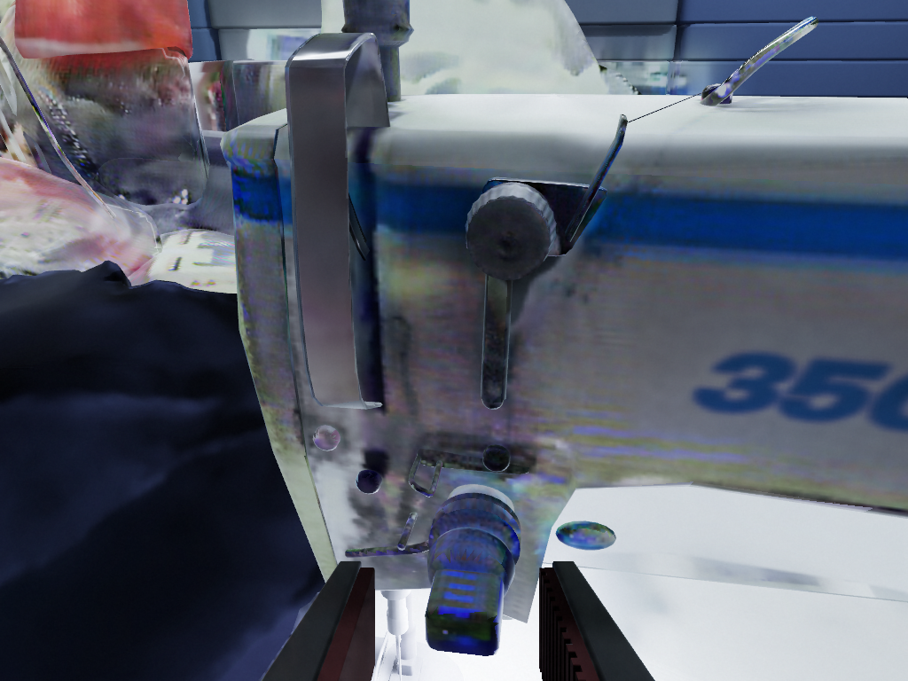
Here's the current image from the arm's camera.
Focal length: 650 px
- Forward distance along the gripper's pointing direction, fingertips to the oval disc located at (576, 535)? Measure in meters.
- Around 0.045 m
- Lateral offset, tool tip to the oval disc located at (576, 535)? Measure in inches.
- Right by 1.3 in
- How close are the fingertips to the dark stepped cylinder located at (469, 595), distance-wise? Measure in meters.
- Around 0.012 m
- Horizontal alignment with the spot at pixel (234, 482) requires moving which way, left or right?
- Left
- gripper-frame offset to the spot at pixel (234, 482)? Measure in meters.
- Left by 0.115 m, down by 0.022 m and forward by 0.203 m
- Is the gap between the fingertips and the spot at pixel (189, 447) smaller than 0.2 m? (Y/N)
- N
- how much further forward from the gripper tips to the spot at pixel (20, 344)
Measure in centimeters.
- Around 25.2 cm
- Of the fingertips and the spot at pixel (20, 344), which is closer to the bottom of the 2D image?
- The fingertips
